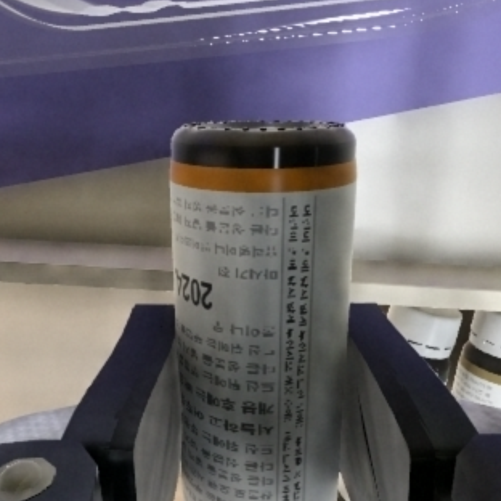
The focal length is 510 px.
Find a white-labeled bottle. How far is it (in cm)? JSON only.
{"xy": [299, 207], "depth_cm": 5.5}
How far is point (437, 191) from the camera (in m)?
0.166
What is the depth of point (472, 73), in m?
0.155
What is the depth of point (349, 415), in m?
0.067
